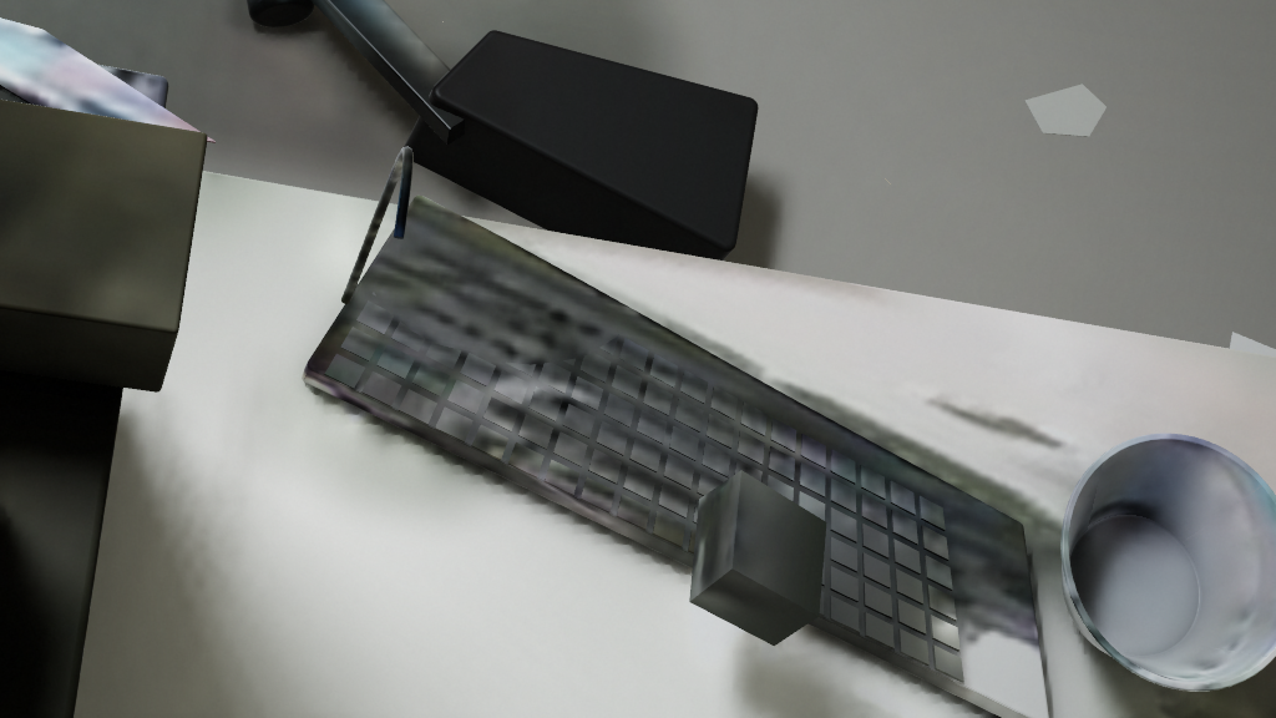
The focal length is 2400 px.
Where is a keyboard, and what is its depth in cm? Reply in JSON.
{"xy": [502, 373], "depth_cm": 144.5}
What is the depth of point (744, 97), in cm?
229.3
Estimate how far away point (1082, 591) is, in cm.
153.1
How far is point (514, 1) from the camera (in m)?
2.415
